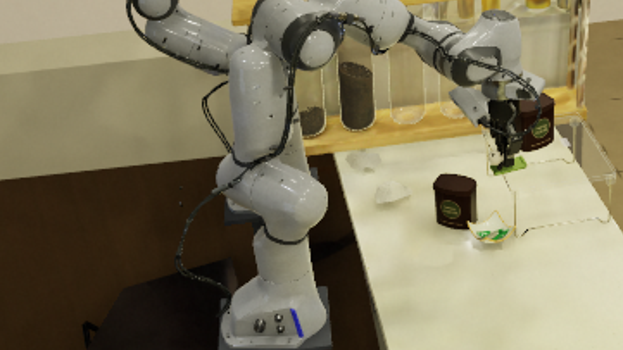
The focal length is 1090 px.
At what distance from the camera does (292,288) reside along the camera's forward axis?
2.206 meters

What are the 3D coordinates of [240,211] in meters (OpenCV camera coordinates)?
(-0.173, 0.089, 2.680)

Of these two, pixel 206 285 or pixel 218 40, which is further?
pixel 206 285

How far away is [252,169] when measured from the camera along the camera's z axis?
2.101 meters

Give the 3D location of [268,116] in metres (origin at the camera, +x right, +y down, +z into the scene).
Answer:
(-0.079, -0.107, 2.003)

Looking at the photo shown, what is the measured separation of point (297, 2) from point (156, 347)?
1586mm

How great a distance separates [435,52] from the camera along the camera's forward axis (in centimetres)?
220.3

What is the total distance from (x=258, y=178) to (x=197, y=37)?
0.503m

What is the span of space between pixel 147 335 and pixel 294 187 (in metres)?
1.365

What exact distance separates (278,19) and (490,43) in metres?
0.467

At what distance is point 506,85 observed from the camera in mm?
2219

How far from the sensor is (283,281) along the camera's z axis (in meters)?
2.194

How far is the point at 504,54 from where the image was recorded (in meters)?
2.183

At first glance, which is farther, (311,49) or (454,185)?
(454,185)

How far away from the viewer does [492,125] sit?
237.0cm

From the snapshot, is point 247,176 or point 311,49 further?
point 247,176

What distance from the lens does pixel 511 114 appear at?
7.441 ft
